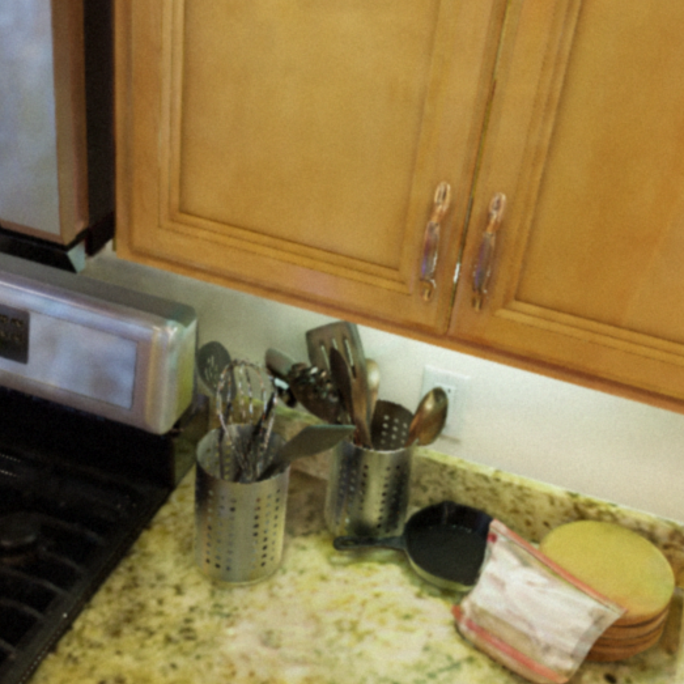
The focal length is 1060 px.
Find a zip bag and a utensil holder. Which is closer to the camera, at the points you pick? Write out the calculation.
Zip bag: at (544, 634), depth ≈ 134.1 cm
Utensil holder: at (340, 515), depth ≈ 149.4 cm
Depths: 134.1 < 149.4
Closer to the camera: zip bag
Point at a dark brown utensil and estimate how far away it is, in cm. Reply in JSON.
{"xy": [338, 364], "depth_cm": 140.4}
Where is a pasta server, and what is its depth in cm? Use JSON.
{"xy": [300, 378], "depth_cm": 141.1}
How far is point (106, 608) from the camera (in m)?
1.362
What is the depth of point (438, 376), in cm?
149.2
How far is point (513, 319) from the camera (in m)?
1.038
